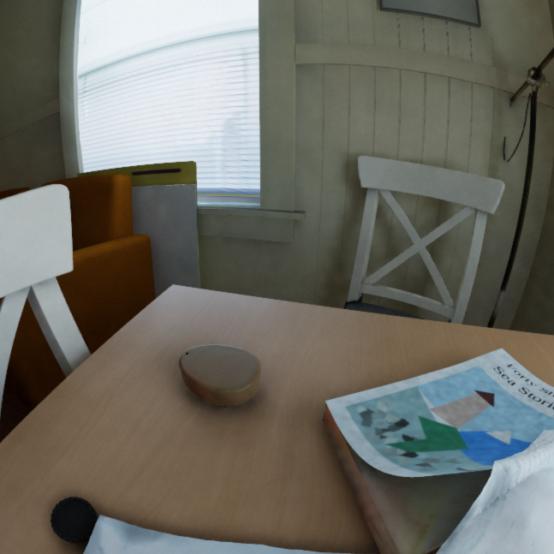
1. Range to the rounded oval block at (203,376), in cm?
21.6 centimeters
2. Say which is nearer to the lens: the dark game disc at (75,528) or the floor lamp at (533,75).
The dark game disc
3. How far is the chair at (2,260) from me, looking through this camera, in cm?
20.9 centimeters
